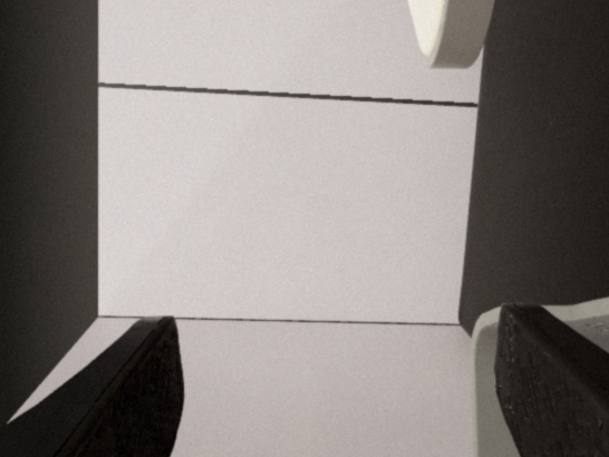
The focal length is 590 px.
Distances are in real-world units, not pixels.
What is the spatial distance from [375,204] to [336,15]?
0.336m

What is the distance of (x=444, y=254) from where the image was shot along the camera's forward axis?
1082mm

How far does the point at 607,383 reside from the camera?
0.281 ft

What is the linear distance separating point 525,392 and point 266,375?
792 mm

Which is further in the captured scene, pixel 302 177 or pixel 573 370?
pixel 302 177

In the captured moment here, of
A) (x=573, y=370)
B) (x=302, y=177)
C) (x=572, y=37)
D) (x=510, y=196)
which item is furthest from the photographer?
(x=302, y=177)

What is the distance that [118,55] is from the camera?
98.5 cm

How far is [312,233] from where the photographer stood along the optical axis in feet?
3.488

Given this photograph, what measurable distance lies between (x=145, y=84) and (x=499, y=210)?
616 millimetres

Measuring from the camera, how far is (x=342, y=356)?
3.113 feet

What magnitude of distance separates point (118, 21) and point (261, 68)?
24.7 centimetres

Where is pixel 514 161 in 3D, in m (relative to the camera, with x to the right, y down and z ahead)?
(0.307, -0.099, 0.852)

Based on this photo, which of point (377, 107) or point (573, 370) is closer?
point (573, 370)

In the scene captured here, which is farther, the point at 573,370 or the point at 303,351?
the point at 303,351

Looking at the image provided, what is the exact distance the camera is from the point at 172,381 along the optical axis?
0.118 metres

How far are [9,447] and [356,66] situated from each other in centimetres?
98.6

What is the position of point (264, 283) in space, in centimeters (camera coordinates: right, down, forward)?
(-7.1, 9.7, 107.9)

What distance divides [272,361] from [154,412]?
0.828 meters

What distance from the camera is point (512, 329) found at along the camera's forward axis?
4.44 inches

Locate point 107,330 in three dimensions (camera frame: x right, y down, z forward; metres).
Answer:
(-0.329, 0.169, 1.017)

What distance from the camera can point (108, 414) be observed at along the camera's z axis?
0.089 m

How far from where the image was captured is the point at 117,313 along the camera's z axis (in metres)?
1.078

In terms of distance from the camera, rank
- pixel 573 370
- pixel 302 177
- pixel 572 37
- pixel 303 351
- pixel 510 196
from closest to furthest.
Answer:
pixel 573 370 → pixel 572 37 → pixel 510 196 → pixel 303 351 → pixel 302 177
